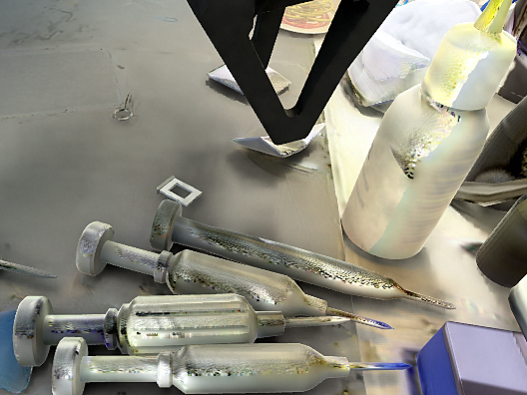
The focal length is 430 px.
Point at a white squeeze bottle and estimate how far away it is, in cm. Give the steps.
Location: (422, 189)
Edge pixels: (367, 155), (455, 193)
Size in pixels = sqrt((455 - 367)**2 + (193 - 155)**2) = 96 px
Real size ~ 3.4 cm
Depth = focal length * real size / size in pixels = 430 * 3.4 / 96 = 15.2 cm
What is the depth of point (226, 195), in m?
0.201
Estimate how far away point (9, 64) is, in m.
0.273
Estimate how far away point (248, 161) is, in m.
0.219
